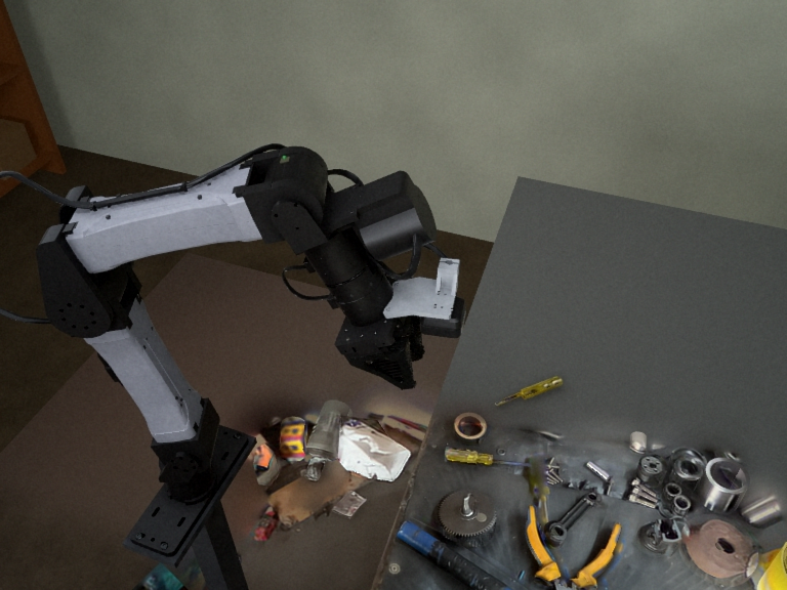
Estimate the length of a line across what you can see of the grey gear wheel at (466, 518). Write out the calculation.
Actual size ≈ 7.9 cm
Edges: (436, 518), (496, 518)
Size in the image = 496 - 436 = 60 px
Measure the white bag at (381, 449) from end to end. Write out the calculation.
Actual size ≈ 21.9 cm
Edges: (339, 444), (410, 453)
Size in the image = √((410 - 339)² + (453 - 444)²) = 72 px
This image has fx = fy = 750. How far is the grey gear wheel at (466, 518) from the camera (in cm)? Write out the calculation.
Depth = focal length × actual size / size in the image = 750 × 7.9 / 60 = 98.8 cm
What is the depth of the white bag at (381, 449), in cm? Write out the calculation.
Depth = focal length × actual size / size in the image = 750 × 21.9 / 72 = 228.1 cm
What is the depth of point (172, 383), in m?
0.865
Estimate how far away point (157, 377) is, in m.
0.841
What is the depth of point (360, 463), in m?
2.245
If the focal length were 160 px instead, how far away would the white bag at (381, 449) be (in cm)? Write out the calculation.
Depth = focal length × actual size / size in the image = 160 × 21.9 / 72 = 48.7 cm
